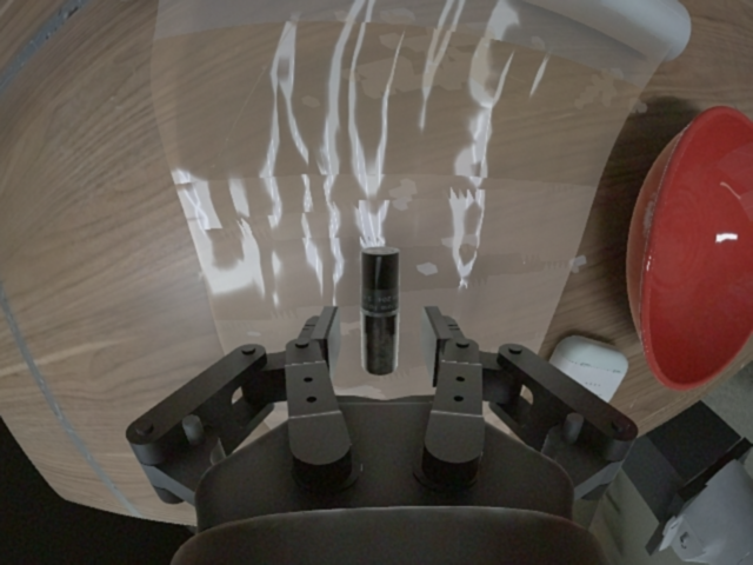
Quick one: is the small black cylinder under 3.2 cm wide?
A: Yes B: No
A
